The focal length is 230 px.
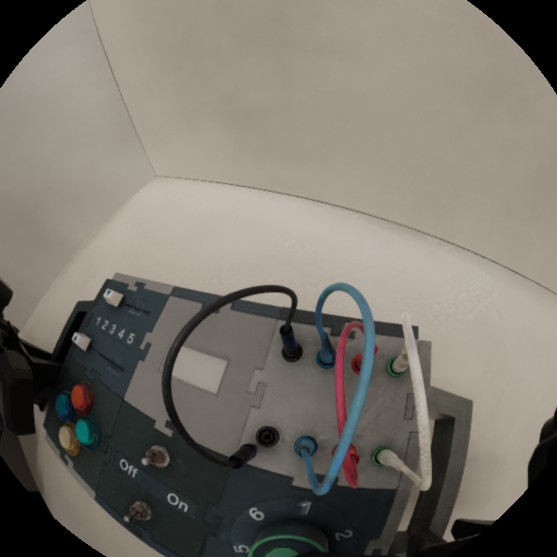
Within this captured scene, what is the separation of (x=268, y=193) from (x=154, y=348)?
332 mm

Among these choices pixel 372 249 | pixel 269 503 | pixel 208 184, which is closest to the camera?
pixel 269 503

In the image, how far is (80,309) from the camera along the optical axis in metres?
0.20

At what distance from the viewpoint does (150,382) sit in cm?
14.1

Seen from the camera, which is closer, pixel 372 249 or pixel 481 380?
pixel 481 380

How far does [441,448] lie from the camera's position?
95 mm

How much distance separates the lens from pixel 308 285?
274mm

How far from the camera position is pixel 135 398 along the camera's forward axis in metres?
0.13

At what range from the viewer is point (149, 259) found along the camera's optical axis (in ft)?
1.15

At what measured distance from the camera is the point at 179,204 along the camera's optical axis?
1.436 ft

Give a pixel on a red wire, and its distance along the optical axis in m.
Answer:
(345, 334), 0.066 m

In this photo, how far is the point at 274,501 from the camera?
88mm

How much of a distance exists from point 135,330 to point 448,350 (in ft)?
1.03

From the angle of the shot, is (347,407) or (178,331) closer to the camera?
(347,407)

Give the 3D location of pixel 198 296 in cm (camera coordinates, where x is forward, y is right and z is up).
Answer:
(18.1, -6.6, -1.5)

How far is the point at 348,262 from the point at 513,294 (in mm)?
267

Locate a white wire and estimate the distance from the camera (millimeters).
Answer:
(425, 463), 34 millimeters

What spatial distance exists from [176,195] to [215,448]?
1.640 feet

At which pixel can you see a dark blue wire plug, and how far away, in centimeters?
[292, 346], 12.6 centimeters

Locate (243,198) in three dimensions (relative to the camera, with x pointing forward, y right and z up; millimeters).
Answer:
(405, -65, 149)

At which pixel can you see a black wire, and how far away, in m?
[187, 440], 0.050 m
